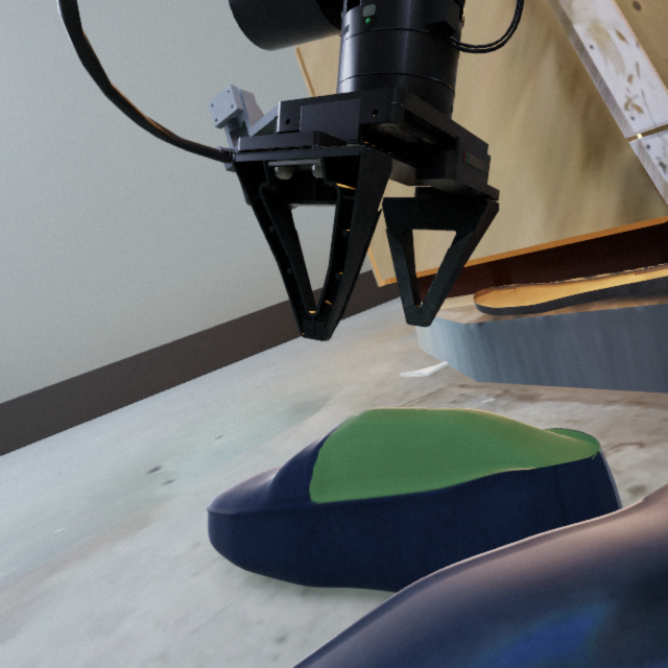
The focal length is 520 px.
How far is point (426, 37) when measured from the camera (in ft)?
0.742

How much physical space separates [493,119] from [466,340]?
0.228 metres

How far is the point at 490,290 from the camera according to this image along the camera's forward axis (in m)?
0.563

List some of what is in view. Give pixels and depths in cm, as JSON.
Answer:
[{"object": "brown shoe sole", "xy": [609, 288], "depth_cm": 39.2}]

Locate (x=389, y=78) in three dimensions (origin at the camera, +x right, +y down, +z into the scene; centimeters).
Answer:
(2.4, -11.1, 22.8)

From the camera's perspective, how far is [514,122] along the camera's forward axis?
51.5 cm

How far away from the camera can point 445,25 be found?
0.225 m

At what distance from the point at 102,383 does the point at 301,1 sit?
128.4cm

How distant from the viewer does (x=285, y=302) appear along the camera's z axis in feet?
5.250

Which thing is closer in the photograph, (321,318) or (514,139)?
(321,318)

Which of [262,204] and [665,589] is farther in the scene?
[262,204]

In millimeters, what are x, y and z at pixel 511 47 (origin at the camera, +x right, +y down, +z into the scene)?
(164, -265, 484)

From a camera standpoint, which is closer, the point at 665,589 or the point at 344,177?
the point at 665,589

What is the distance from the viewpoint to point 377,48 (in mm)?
228

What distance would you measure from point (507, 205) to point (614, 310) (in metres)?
0.217

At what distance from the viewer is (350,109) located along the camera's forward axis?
0.211m

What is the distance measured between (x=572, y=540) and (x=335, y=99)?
7.07 inches

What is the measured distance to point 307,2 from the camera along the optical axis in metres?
0.263
